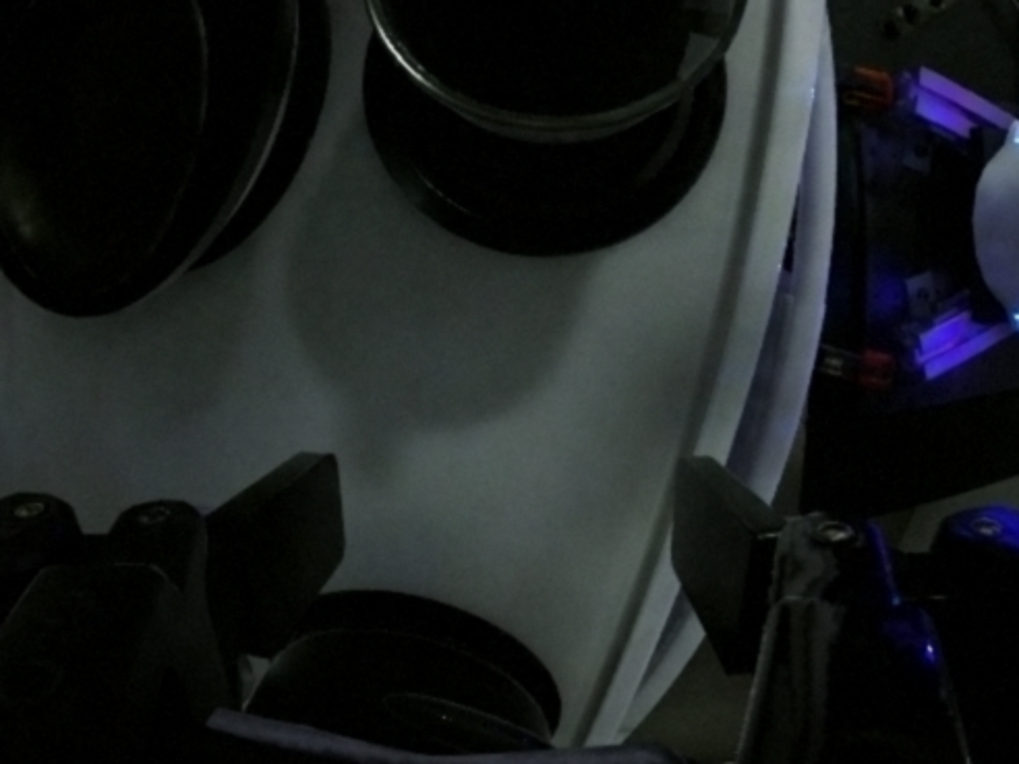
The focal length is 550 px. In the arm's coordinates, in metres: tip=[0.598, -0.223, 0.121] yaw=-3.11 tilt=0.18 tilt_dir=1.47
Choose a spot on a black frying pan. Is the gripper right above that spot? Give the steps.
Black frying pan: pixel (73, 77)
Where the gripper would land: (535, 314)
Gap right in the picture ≈ -0.289 m
Gap up in the picture ≈ 0.158 m
Picture right, in the arm's axes = (cos(yaw), sin(yaw)) = (cos(-3.11), sin(-3.11)) = (-1.000, -0.032)
Picture up, in the arm's axes = (-sin(yaw), cos(yaw)) = (0.032, -1.000)
Move = gap right * picture right + gap up * picture up = -0.289 * (-1.000, -0.032) + 0.158 * (0.032, -1.000) = (0.294, -0.149) m
Goal = tip + move = (0.598, -0.223) + (0.294, -0.149) = (0.892, -0.372) m
Length of the move = sqrt(0.294^2 + (-0.149)^2) = 0.330 m
Lined up (within 0.02 m)? 0.330 >= 0.02, so no
